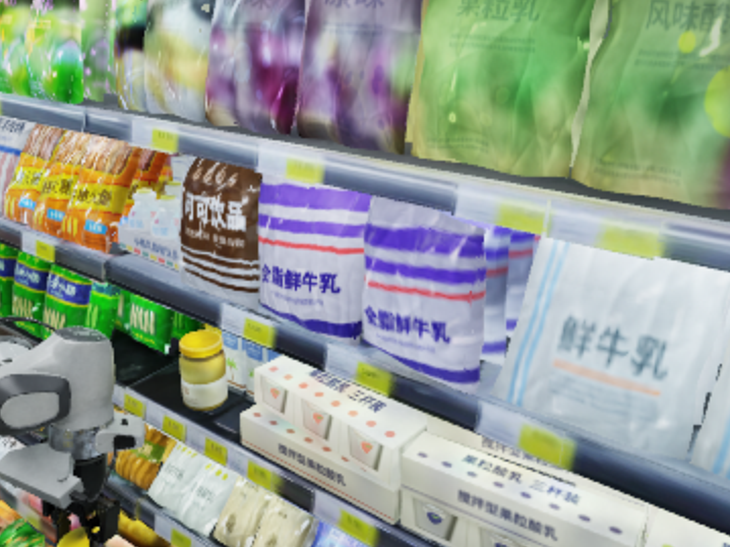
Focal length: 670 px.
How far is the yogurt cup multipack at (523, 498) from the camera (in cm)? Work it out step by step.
Real size ≈ 7.5 cm
Edge pixels: (508, 536), (535, 472)
Apparent size = √((535 − 508)² + (536 − 472)²) = 69 px
Distance from the camera = focal length × real size / apparent size = 670 × 7.5 / 69 = 72.8 cm
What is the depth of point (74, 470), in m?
0.953
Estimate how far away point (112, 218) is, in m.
1.042
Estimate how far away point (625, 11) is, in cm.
56.8
